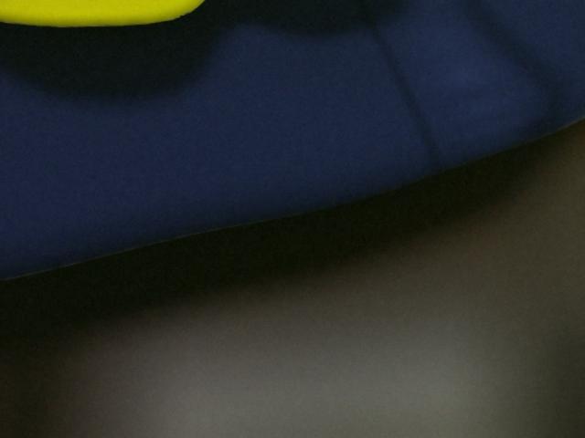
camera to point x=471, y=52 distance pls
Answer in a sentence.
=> It's roughly 0.089 m from the lens.
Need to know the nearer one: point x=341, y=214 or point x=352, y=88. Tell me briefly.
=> Should be point x=352, y=88.
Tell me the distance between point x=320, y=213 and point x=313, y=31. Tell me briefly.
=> About 0.041 m, straight-line.
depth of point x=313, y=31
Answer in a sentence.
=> Point x=313, y=31 sits about 0.088 m away.
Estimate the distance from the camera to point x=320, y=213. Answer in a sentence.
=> It's about 0.119 m away.
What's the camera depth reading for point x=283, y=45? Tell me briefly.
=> Somewhere near 0.087 m.
